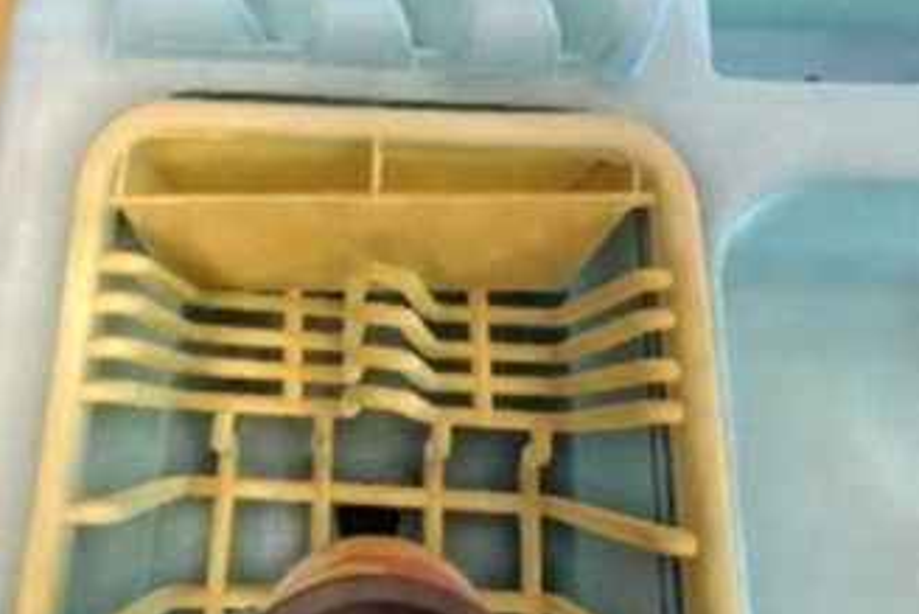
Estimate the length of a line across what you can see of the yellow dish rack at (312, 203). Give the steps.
True size ≈ 12.8 cm
Edges: (42, 438), (722, 429)
Apparent size = sqrt((722 - 42)^2 + (438 - 429)^2) = 680 px
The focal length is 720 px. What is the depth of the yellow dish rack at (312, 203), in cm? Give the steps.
Depth = focal length * true size / apparent size = 720 * 12.8 / 680 = 13.6 cm
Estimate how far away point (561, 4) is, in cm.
16.0
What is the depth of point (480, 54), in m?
0.16
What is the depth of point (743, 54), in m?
0.21
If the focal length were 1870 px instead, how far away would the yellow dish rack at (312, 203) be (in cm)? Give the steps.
Depth = focal length * true size / apparent size = 1870 * 12.8 / 680 = 35.2 cm
